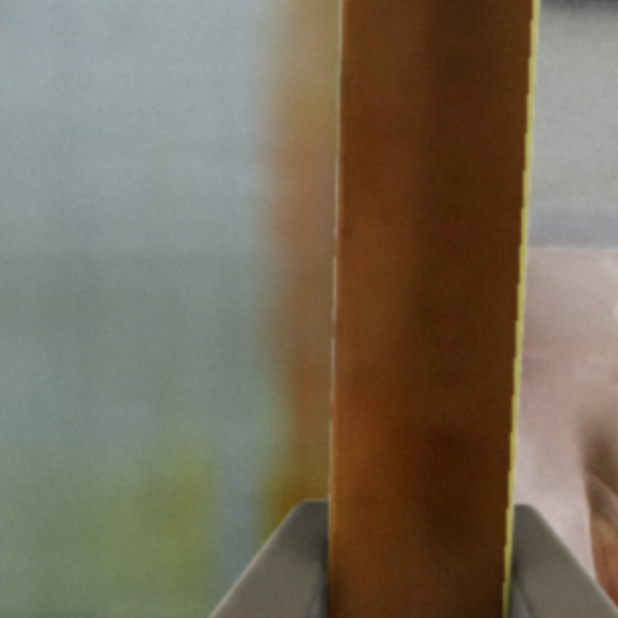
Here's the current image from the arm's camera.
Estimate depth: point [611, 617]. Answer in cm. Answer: 8.6 centimeters
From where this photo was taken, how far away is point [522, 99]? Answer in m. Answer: 0.081 meters
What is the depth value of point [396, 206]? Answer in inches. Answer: 3.3 inches
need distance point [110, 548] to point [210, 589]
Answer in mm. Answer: 13 millimeters
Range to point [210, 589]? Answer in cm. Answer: 16.5 centimeters
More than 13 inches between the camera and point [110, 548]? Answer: No
